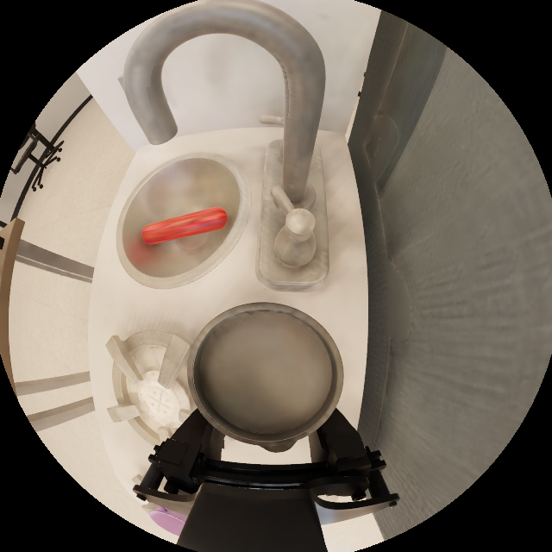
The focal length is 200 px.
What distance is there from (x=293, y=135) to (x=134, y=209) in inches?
8.14

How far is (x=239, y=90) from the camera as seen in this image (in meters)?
0.143

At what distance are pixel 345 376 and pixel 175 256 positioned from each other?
0.222 m

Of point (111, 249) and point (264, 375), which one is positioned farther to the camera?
point (111, 249)

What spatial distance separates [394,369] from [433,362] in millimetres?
71

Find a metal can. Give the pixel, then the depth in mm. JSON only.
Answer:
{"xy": [291, 377], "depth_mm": 76}

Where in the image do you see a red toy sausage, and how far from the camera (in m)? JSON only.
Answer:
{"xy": [191, 224], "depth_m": 0.186}

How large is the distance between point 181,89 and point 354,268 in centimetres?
26.2

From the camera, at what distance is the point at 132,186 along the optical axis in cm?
18.5

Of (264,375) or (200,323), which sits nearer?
(264,375)

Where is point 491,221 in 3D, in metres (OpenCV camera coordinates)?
(0.128, -0.033, 0.063)

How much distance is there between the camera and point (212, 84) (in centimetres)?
13.1

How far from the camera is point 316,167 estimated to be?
166 mm

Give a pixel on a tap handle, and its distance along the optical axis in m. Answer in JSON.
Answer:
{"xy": [301, 250], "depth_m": 0.121}

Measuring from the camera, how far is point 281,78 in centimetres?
12.8

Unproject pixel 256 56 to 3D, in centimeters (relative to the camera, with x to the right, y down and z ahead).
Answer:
(-1.8, -20.5, 10.1)

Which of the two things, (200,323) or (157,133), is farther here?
(200,323)

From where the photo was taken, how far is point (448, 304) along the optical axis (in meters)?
0.108

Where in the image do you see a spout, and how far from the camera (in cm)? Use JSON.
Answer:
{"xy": [154, 120], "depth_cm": 6.6}

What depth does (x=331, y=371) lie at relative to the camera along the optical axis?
76 millimetres

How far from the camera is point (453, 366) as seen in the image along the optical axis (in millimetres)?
90
